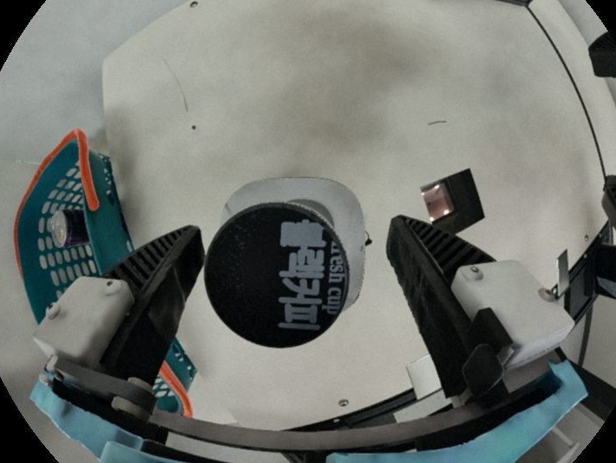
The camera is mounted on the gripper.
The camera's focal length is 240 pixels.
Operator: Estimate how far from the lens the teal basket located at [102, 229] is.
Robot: Approx. 18.5 cm.
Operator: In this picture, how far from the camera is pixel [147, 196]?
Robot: Approx. 22.5 cm.
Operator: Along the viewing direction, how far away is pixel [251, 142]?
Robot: Approx. 21.9 cm.
